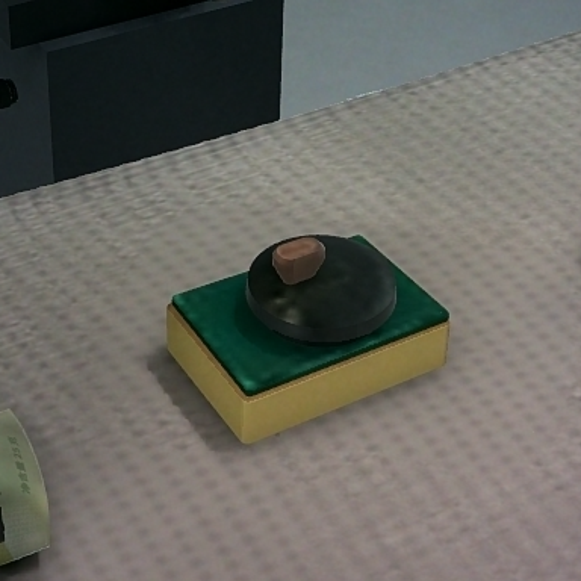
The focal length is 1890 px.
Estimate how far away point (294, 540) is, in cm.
71.8
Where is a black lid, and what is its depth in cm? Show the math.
Pixel: (354, 295)
Edges: (247, 290), (396, 290)
Apparent size = 396 - 247 = 149 px
Real size ≈ 6.0 cm
Distance = focal length · real size / apparent size = 1890 · 6.0 / 149 = 76.1 cm
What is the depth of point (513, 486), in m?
0.75
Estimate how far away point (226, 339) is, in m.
0.76
